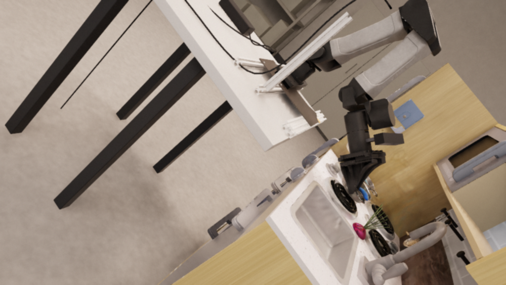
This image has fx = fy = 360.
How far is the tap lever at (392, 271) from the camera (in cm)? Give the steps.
Physical size ≈ 5.5 cm
Opposite edges: (382, 277), (406, 265)
Size in the image = √((406 - 382)² + (277 - 265)²) = 27 px
Distance from the camera = focal length · physical size / size in the image = 360 · 5.5 / 27 = 73.3 cm
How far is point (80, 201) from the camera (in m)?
1.107
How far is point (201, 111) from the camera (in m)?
2.093
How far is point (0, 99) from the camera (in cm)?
111.2
